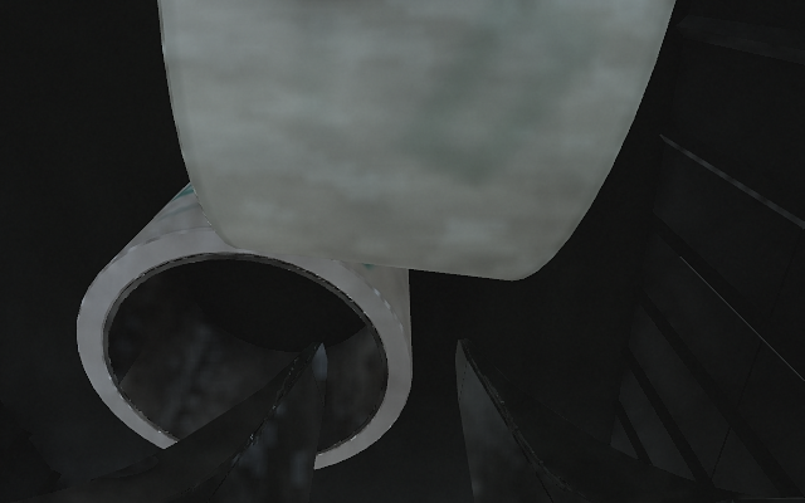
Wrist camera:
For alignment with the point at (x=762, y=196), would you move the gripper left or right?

right

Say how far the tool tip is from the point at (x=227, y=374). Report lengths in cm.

7.6 cm

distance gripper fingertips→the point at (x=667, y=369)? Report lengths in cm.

10.2 cm

